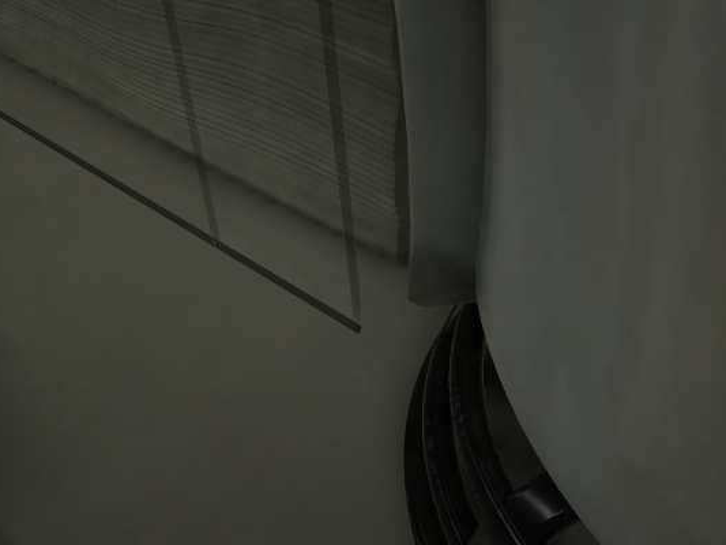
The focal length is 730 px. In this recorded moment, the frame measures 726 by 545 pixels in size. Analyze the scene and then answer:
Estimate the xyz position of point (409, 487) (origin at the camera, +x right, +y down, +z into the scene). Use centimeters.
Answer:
(1.0, 4.6, 15.8)

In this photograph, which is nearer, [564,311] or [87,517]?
[564,311]

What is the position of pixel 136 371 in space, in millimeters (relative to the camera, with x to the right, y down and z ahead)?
(-59, 26, 189)

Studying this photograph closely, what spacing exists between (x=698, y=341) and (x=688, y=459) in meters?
0.02

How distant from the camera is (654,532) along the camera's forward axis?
9.3 cm

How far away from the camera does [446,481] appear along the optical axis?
0.14 metres

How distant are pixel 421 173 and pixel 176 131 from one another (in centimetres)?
15.1

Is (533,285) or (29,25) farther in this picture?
(29,25)

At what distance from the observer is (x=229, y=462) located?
0.549 feet

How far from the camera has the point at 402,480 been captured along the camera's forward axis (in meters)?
0.16

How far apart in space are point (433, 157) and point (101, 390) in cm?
11.1

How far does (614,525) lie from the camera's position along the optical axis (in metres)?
0.10

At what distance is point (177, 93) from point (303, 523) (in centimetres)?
14.6

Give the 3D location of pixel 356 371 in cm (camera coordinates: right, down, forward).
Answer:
(-0.2, 2.5, 18.5)

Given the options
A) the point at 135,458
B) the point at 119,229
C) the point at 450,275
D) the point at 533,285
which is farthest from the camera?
the point at 119,229

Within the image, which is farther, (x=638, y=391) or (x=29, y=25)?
(x=29, y=25)

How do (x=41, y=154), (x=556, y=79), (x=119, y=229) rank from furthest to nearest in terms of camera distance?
(x=41, y=154) > (x=119, y=229) > (x=556, y=79)

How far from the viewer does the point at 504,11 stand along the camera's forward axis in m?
0.09

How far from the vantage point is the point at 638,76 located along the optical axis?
0.213ft

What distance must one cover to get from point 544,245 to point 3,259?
186 mm

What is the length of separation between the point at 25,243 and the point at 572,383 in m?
0.19

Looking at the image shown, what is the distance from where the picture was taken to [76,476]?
167 mm

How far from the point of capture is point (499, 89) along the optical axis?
0.10 m
